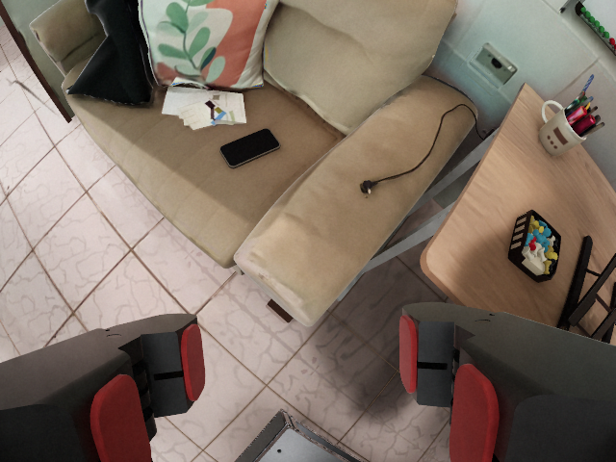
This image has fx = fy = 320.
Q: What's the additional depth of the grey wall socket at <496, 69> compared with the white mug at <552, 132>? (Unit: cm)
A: It's 22.2 cm farther away.
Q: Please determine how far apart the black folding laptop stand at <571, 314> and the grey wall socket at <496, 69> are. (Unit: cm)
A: Best guess: 68.1 cm.
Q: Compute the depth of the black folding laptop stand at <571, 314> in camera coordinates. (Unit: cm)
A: The camera is 39.5 cm from the black folding laptop stand at <571, 314>.
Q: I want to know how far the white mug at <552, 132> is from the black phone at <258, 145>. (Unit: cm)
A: My estimate is 68.7 cm.
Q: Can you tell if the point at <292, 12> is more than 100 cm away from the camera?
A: no
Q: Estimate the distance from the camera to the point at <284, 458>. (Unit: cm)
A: Estimated at 58.1 cm.
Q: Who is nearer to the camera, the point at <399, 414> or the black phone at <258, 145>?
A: The black phone at <258, 145> is closer to the camera.
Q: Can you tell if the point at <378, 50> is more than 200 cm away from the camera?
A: no
